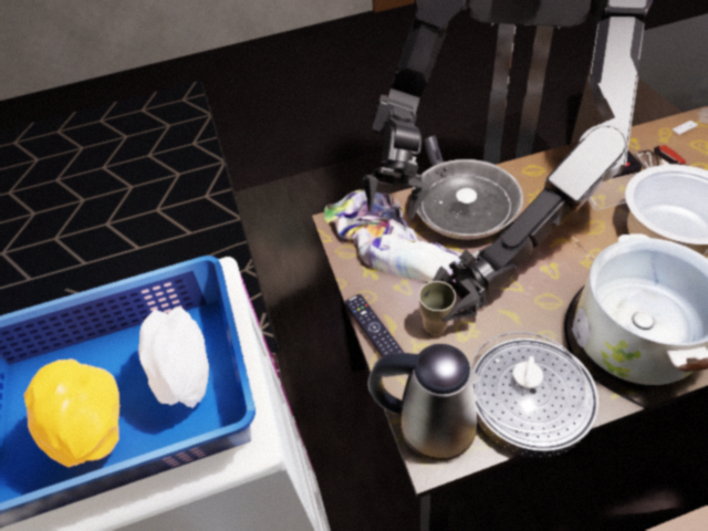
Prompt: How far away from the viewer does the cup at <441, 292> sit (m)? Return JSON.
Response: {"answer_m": 1.24}

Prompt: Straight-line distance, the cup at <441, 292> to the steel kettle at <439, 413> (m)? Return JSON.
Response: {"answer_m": 0.33}

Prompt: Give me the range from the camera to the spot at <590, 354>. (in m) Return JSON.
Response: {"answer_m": 1.15}

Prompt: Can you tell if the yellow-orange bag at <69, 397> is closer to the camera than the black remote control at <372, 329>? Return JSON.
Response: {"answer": true}

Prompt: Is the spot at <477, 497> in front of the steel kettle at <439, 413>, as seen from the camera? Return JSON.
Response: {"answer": false}

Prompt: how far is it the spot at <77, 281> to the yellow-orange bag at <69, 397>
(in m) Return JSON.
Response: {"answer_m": 1.91}

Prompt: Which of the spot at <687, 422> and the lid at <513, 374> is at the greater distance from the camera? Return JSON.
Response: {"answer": "spot at <687, 422>"}

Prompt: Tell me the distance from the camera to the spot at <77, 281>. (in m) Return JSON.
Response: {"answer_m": 2.40}

